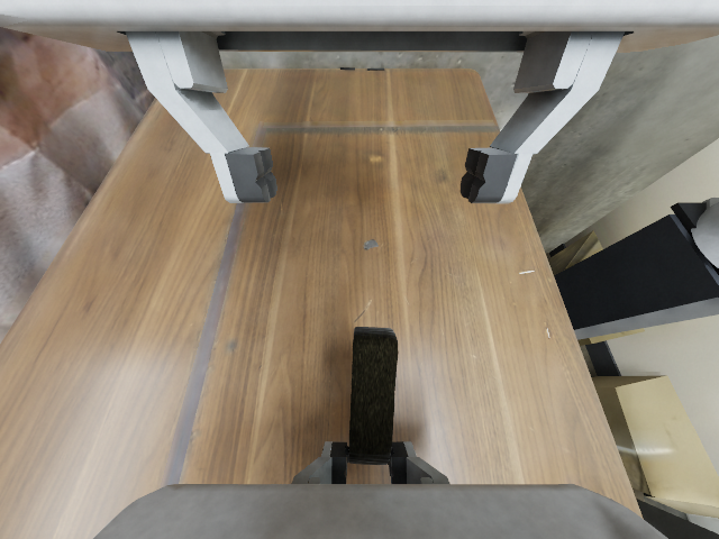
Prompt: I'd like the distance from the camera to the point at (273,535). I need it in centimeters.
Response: about 8.1 centimeters

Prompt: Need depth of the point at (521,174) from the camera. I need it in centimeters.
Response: about 8.1 centimeters

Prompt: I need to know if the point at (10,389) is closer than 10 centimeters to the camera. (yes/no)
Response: no

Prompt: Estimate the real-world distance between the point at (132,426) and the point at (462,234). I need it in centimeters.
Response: about 48.6 centimeters

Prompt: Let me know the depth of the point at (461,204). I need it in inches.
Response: about 15.4 inches

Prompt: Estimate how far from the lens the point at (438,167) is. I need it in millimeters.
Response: about 428 millimeters

